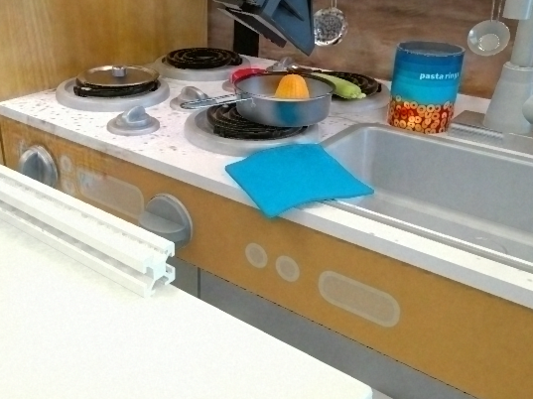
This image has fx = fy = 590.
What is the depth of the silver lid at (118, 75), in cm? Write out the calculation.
Real span ≈ 9.7 cm
Endpoints: (78, 75), (159, 75)
Apparent span = 159 - 78 = 81 px
Depth = focal length × real span / apparent span = 590 × 9.7 / 81 = 70.7 cm
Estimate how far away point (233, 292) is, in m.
0.515
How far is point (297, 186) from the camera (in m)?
0.454
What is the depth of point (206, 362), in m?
0.222
